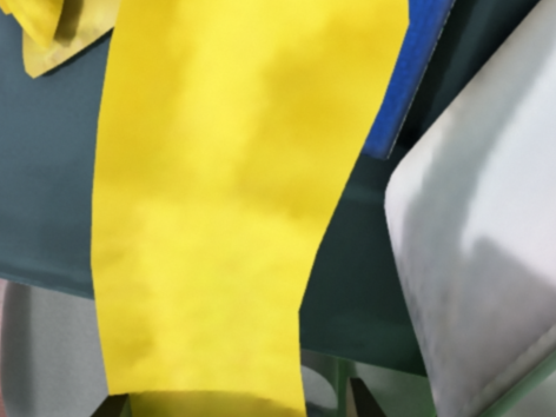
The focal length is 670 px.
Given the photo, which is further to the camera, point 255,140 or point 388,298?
point 388,298

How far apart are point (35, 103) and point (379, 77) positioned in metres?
0.205

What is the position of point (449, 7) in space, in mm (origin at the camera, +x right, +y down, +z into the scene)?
(51, -60, 201)

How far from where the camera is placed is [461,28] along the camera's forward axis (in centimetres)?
23.1

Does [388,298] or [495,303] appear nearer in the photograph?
[495,303]

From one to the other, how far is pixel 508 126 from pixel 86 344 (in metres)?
0.663

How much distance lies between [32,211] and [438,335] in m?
0.171

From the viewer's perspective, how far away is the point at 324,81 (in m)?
0.067

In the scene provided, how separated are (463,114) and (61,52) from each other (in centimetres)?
13.8

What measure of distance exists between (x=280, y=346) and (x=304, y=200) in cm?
2.2

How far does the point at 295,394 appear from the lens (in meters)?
0.089

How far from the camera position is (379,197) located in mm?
259

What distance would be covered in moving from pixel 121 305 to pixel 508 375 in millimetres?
81

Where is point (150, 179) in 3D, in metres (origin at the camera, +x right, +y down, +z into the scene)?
(-0.014, -0.003, 0.072)

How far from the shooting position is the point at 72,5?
22.5 centimetres

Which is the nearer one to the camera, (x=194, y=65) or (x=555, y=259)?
(x=194, y=65)

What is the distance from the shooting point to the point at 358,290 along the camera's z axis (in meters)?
0.277

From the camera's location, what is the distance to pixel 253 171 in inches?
2.86

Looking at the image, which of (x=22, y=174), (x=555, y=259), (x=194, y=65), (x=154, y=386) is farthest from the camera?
(x=22, y=174)

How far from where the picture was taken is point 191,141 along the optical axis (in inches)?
2.78

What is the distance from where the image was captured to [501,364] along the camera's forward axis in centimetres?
13.5

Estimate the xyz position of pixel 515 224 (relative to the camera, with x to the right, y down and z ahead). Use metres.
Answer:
(0.057, 0.004, 0.160)

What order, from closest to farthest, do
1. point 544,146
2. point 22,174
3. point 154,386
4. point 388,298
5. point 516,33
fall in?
point 154,386 → point 544,146 → point 516,33 → point 22,174 → point 388,298
